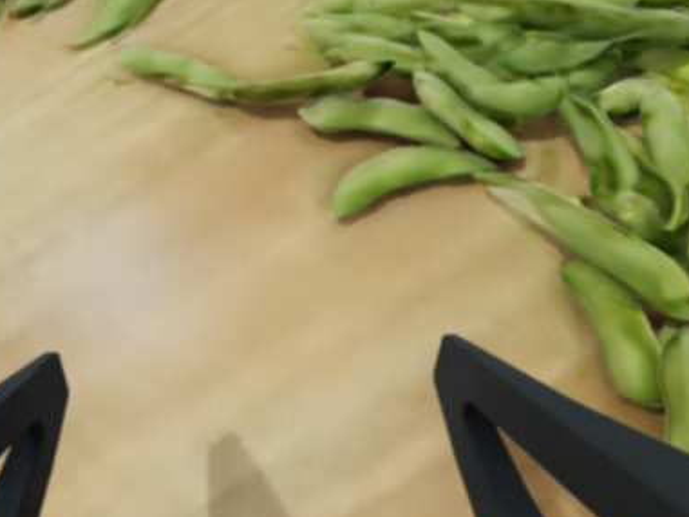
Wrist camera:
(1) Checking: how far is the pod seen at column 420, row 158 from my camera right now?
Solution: About 17.6 centimetres
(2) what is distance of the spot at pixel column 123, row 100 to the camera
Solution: About 19.0 centimetres
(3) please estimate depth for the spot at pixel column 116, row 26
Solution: About 19.6 centimetres
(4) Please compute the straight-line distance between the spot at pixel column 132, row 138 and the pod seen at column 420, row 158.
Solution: About 11.7 centimetres
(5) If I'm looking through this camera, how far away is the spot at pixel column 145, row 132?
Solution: About 18.6 centimetres
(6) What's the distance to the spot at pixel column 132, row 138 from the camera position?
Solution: About 18.5 centimetres
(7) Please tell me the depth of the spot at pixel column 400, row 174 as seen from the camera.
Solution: About 17.4 centimetres
